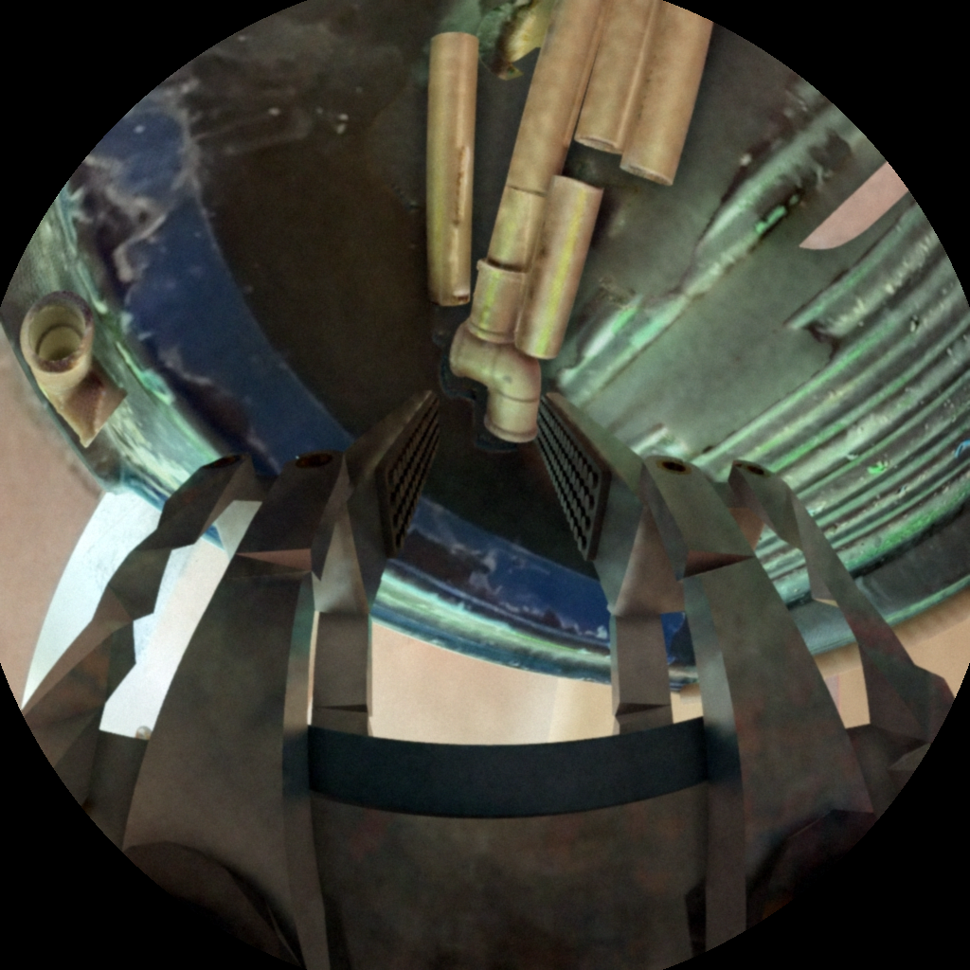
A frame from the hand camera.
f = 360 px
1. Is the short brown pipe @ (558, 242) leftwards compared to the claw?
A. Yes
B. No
B. No
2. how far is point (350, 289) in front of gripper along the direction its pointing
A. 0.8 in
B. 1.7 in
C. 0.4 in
A. 0.8 in
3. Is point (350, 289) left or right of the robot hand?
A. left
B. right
A. left
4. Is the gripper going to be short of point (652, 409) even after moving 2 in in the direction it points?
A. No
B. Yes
A. No
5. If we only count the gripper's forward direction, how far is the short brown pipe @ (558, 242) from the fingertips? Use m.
0.006 m
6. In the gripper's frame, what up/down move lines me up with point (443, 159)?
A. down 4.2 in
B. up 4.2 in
B. up 4.2 in
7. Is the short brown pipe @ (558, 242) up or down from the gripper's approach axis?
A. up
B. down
A. up
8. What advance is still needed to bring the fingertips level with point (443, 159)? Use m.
0.015 m
